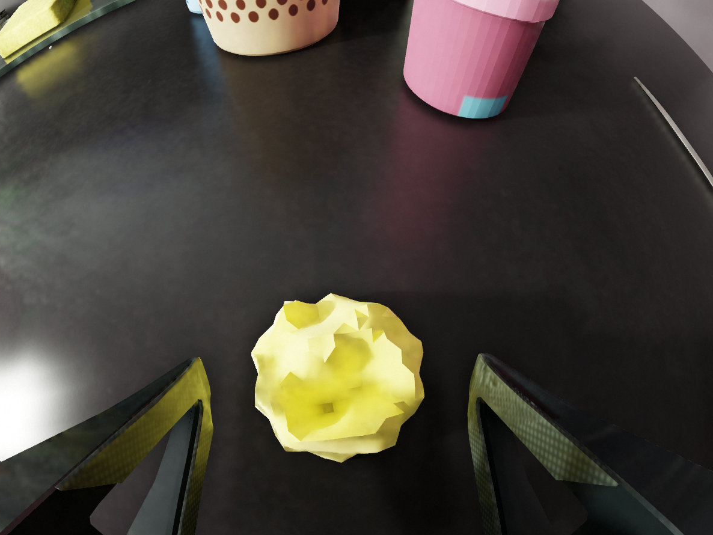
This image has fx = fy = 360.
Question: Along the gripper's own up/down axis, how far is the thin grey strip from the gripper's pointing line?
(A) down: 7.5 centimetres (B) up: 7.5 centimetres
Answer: (B)

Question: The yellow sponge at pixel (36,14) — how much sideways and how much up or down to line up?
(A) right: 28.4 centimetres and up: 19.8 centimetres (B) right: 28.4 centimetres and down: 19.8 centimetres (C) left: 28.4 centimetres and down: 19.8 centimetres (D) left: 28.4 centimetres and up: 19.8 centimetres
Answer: (D)

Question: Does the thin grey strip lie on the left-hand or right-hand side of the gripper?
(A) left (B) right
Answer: (B)

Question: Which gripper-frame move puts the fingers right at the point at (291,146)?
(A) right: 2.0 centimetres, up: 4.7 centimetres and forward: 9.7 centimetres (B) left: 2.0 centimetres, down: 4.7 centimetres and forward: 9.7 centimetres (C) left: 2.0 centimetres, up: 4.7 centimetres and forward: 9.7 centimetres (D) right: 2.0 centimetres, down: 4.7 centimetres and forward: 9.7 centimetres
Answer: (C)

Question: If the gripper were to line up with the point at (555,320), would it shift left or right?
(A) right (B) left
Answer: (A)

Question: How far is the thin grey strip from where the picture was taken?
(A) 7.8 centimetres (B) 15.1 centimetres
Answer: (B)

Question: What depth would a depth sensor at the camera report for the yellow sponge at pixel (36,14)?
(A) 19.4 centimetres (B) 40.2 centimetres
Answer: (A)

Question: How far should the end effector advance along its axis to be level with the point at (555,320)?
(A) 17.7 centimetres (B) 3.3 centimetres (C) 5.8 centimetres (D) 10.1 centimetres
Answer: (B)

